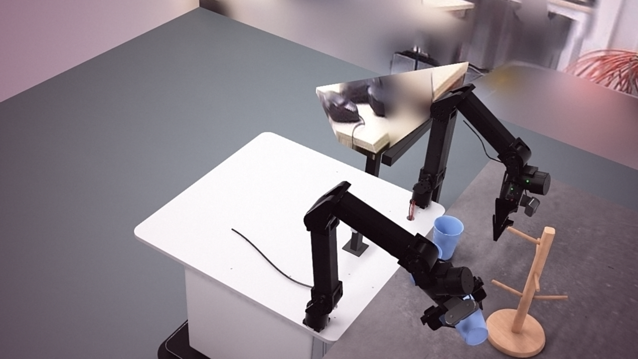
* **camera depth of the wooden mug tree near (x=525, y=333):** 1.9 metres
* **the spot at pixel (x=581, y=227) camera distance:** 2.3 metres
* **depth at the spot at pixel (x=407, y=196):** 2.4 metres
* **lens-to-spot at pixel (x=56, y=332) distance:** 2.8 metres
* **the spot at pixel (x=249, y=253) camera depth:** 2.1 metres
